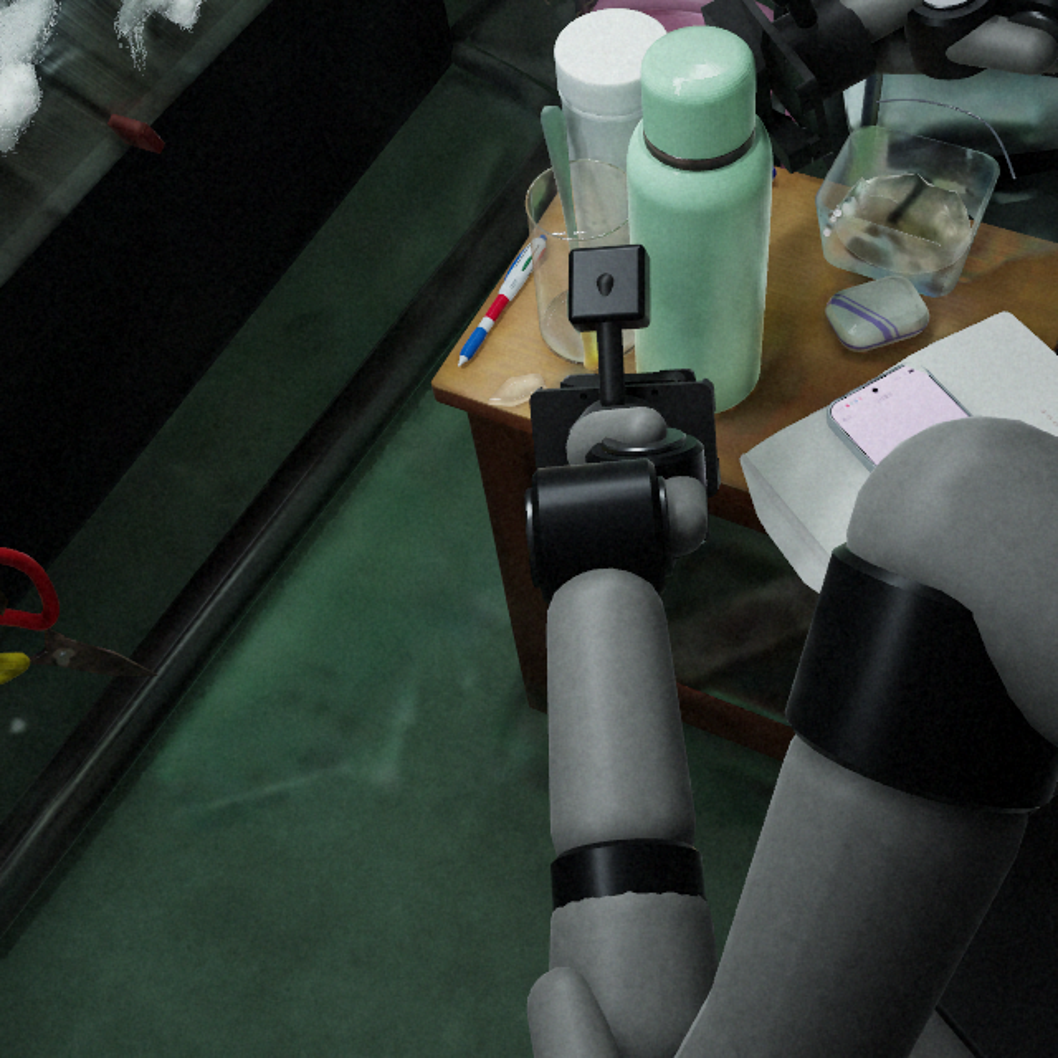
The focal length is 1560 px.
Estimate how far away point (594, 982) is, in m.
0.610
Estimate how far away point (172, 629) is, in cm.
143.9
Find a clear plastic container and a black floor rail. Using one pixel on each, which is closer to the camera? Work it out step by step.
Clear plastic container: at (898, 214), depth ≈ 105.8 cm
Black floor rail: at (55, 817), depth ≈ 135.1 cm
Depths: 105.8 < 135.1
Closer to the camera: clear plastic container
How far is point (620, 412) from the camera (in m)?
0.770
